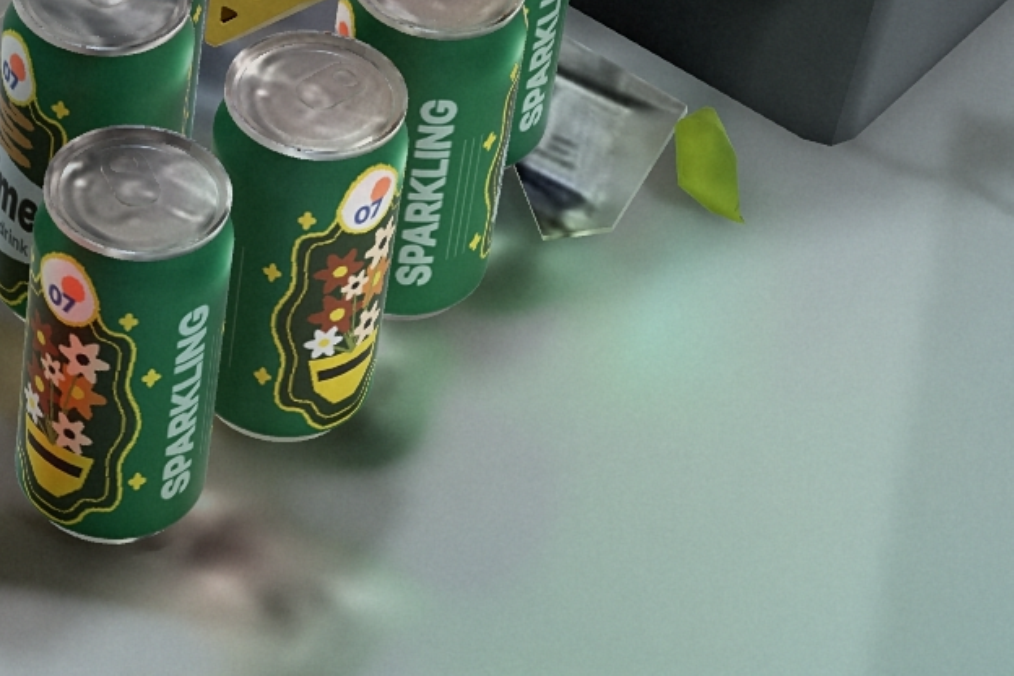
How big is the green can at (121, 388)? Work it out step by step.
Physical span: about 12.6 cm
Endpoints: (109, 542), (142, 125)
Apparent span = sqrt((142 - 109)^2 + (542 - 125)^2) = 418 px
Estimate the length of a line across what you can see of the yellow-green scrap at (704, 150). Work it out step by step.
Physical span: about 3.3 cm
Endpoints: (699, 109), (712, 212)
Apparent span = sqrt((712 - 699)^2 + (212 - 109)^2) = 104 px
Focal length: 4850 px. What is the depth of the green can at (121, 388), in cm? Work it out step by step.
Distance from the camera = focal length * physical span / apparent span = 4850 * 12.6 / 418 = 146.2 cm
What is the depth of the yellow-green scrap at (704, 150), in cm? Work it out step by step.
Distance from the camera = focal length * physical span / apparent span = 4850 * 3.3 / 104 = 153.9 cm
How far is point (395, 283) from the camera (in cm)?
148.0
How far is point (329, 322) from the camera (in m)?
1.416
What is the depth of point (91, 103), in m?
1.407
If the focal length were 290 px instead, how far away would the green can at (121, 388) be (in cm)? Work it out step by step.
Distance from the camera = focal length * physical span / apparent span = 290 * 12.6 / 418 = 8.7 cm
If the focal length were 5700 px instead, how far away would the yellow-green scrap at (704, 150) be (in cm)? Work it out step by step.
Distance from the camera = focal length * physical span / apparent span = 5700 * 3.3 / 104 = 180.9 cm
